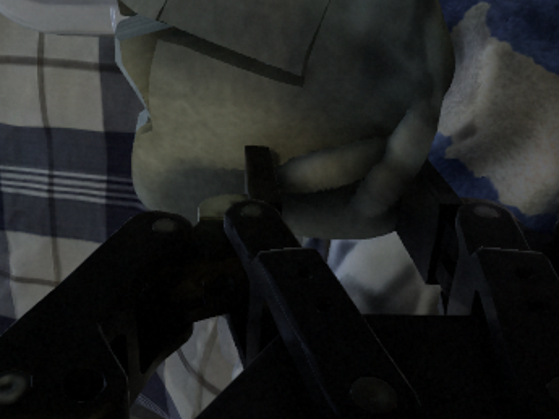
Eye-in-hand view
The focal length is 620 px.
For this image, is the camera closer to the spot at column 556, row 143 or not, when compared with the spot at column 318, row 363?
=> No
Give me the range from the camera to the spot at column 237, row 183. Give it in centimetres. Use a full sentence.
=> In this image, the depth of the spot at column 237, row 183 is roughly 17.8 centimeters.
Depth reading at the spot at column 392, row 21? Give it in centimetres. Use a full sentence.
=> The spot at column 392, row 21 has a depth from the camera of 14.7 centimeters.
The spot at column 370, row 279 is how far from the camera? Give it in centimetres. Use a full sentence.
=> The camera is separated from the spot at column 370, row 279 by 34.1 centimeters.
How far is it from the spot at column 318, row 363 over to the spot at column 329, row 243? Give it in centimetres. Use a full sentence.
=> The Euclidean distance from the spot at column 318, row 363 to the spot at column 329, row 243 measures 31.3 centimeters.
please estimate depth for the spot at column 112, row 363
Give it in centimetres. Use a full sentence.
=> From the lens, the spot at column 112, row 363 is about 8.7 centimeters away.
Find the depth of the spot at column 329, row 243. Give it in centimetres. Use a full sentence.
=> From the look of it, the spot at column 329, row 243 is 39.7 centimeters from the camera.
